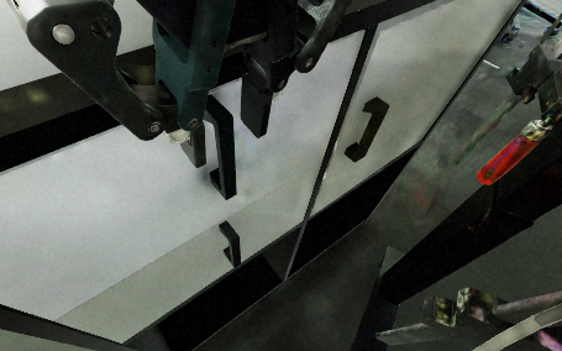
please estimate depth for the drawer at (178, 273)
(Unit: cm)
31.7
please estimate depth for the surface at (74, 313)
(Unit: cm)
23.0
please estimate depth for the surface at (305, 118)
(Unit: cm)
28.6
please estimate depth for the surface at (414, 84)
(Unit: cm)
41.4
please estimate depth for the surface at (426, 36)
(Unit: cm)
34.0
